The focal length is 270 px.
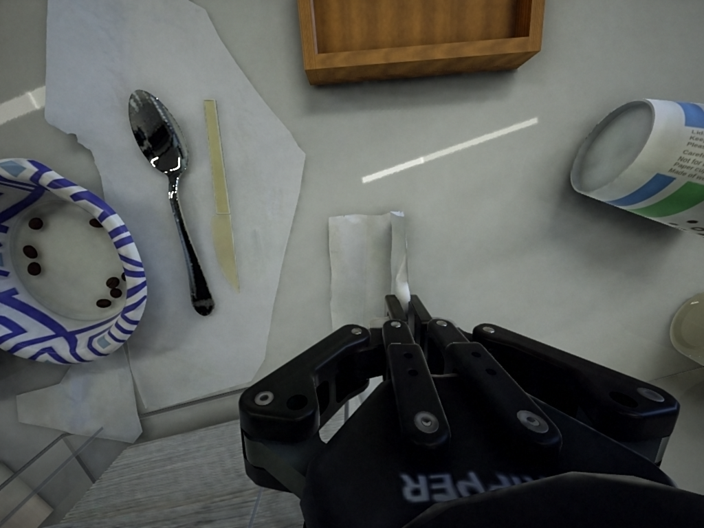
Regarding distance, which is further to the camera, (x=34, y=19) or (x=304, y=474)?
(x=34, y=19)

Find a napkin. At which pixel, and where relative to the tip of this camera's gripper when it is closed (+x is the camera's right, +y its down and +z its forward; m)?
(96,403), offset (-0.277, 0.106, 0.090)

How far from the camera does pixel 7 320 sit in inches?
8.33

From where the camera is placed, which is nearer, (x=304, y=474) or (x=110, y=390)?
(x=304, y=474)

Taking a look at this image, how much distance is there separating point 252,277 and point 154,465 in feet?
0.611

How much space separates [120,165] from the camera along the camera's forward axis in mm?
206

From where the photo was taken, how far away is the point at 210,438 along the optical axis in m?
0.245

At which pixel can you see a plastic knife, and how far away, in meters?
(214, 138), 0.200 meters

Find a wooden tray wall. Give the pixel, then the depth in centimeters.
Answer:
[465,55], 16.9 centimeters

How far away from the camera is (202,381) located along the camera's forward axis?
256 millimetres

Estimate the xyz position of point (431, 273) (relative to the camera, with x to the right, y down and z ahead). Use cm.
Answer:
(6.9, 0.9, 23.1)

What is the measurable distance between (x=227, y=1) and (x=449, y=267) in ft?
0.829

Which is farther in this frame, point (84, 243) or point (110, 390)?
point (110, 390)

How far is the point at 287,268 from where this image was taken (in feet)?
0.751

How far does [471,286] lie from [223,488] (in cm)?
24.7

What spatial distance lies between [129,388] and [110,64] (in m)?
0.272

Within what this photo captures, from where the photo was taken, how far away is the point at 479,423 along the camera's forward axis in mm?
72

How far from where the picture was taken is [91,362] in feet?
0.819

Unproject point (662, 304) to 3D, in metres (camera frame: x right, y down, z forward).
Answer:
(0.277, 0.037, 0.238)

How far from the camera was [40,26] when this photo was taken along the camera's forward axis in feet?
0.608
